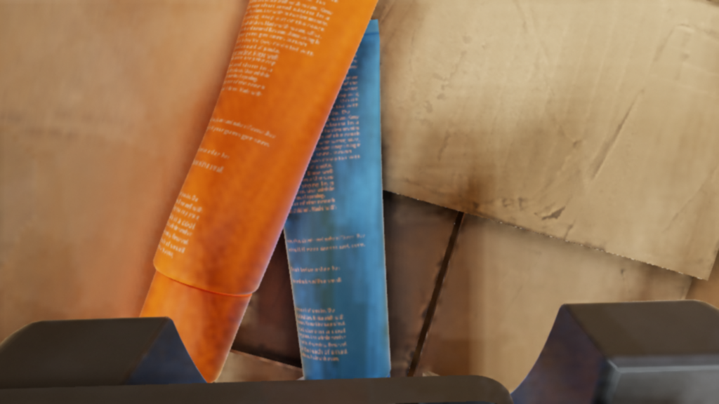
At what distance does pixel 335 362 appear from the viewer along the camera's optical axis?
129 mm

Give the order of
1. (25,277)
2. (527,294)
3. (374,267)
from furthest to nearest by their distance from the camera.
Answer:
1. (527,294)
2. (374,267)
3. (25,277)

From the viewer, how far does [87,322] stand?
0.050 m

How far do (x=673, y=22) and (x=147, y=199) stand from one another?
6.92 inches

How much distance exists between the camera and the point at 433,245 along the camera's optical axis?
0.152 metres

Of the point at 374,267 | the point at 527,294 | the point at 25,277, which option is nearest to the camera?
the point at 25,277

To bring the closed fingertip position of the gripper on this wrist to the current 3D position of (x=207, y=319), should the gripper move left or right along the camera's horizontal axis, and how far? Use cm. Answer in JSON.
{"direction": "left", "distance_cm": 4.4}

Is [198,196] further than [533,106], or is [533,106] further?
[533,106]

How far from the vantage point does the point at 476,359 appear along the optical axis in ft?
0.512

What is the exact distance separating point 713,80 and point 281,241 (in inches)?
6.33

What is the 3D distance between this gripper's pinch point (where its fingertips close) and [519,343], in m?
0.060

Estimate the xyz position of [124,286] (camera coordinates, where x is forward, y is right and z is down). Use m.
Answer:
(0.107, -0.062, 0.022)

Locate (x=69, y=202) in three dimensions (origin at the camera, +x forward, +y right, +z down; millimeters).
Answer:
(80, -57, 0)

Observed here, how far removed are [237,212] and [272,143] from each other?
0.83 inches

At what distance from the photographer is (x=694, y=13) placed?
0.137m

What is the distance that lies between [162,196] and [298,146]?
0.133 ft

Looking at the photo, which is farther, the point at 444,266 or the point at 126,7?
the point at 444,266

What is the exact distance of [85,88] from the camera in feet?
0.245

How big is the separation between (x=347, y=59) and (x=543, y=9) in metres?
0.072

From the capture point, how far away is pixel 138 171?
99 millimetres

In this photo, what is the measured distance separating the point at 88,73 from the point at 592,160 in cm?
14.5

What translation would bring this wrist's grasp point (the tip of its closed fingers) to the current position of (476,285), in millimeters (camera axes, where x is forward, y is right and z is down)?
(0, 41, -37)

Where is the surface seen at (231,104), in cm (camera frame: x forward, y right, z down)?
(11.6, -3.7, -2.8)

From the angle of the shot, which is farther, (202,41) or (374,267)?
(374,267)

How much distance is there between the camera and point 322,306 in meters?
0.130

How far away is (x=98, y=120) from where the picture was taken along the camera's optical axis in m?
0.081
